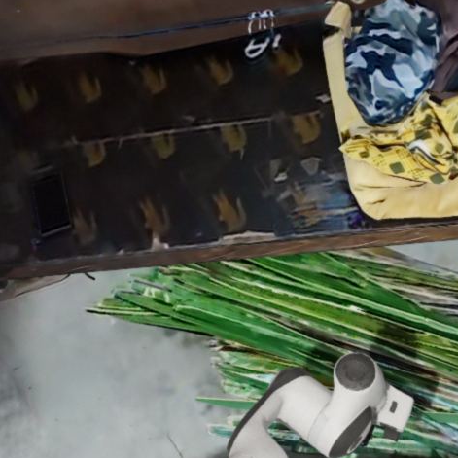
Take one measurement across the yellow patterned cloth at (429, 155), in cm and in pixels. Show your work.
True size ≈ 14.8 cm
Endpoints: (408, 116), (444, 183)
Size in pixels = √((444 − 408)² + (183 − 116)²) = 76 px
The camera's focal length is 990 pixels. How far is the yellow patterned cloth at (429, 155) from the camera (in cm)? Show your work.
Distance from the camera = focal length × true size ÷ size in pixels = 990 × 14.8 ÷ 76 = 192.8 cm
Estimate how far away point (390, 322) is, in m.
2.259
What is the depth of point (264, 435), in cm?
158.0
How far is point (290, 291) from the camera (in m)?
2.345
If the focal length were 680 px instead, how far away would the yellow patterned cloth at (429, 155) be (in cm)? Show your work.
Distance from the camera = focal length × true size ÷ size in pixels = 680 × 14.8 ÷ 76 = 132.4 cm
